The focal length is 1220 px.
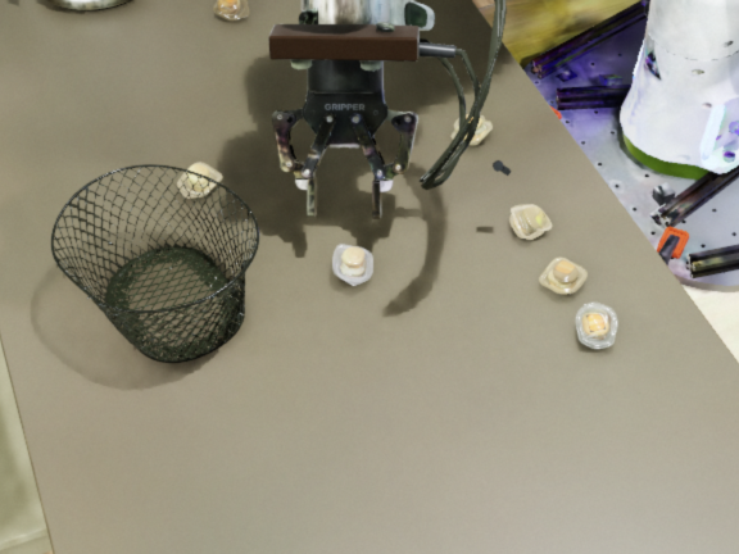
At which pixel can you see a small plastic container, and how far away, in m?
(349, 267), 1.208 m

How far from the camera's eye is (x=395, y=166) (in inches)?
46.52

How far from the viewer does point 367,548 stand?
1.04m

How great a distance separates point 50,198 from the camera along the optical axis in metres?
1.33

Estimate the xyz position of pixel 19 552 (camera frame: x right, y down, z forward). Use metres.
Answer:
(-0.409, 0.322, 1.432)

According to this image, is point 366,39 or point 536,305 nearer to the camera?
point 366,39

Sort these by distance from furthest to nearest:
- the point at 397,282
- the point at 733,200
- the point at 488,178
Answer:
1. the point at 733,200
2. the point at 488,178
3. the point at 397,282

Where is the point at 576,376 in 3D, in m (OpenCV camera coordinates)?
(0.194, 0.093, 1.142)

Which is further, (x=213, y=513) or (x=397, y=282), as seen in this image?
(x=397, y=282)

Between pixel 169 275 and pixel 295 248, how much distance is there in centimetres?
13.1

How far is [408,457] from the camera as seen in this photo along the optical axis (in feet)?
3.60

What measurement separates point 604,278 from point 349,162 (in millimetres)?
312

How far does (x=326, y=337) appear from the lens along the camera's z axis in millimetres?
1188

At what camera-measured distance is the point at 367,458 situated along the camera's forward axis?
1.10m

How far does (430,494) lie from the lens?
107.2 cm

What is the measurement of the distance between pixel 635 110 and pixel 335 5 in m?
0.44

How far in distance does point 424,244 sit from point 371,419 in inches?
8.61

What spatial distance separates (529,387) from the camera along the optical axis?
1.14m

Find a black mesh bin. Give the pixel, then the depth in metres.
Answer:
(196, 257), 1.260 metres
